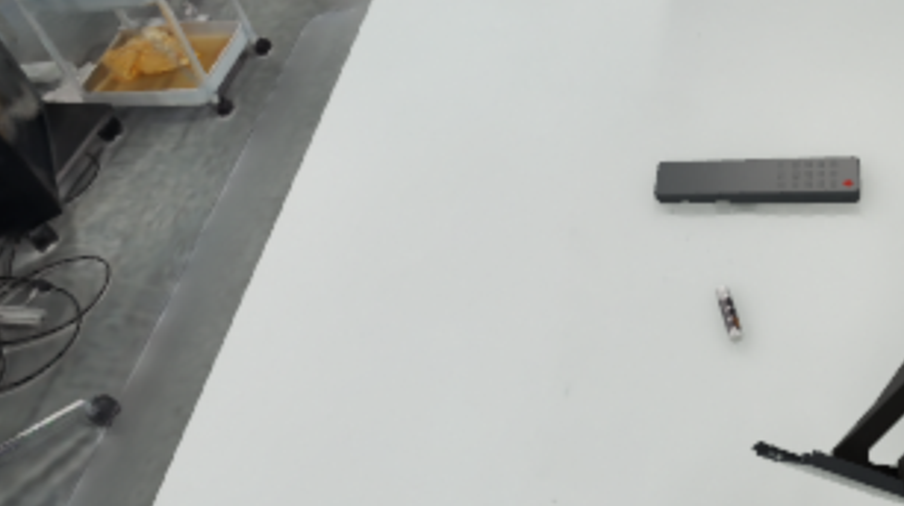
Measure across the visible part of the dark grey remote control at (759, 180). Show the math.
Physical size ≈ 15.1 cm
Edges: (654, 183), (859, 178)
Apparent size = √((859 - 654)² + (183 - 178)²) = 205 px
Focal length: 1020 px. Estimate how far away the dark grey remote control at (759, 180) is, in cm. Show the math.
Depth = focal length × physical size / apparent size = 1020 × 15.1 / 205 = 75.1 cm
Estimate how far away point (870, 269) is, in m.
0.711
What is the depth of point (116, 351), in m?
2.009
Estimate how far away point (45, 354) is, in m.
2.055
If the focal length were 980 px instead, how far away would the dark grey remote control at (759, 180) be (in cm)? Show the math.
Depth = focal length × physical size / apparent size = 980 × 15.1 / 205 = 72.2 cm
